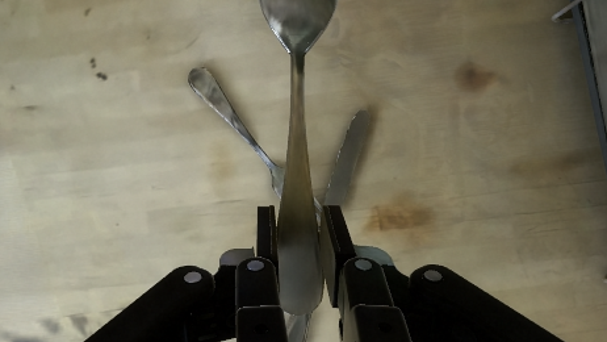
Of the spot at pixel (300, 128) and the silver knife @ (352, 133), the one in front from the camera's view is the spot at pixel (300, 128).
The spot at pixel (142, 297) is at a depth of 11.3 centimetres.
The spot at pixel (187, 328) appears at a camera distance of 12.3 centimetres.
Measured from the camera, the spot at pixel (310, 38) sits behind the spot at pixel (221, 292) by 6.4 centimetres.
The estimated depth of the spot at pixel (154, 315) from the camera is 10.8 centimetres.
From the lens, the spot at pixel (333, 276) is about 14.7 centimetres away.
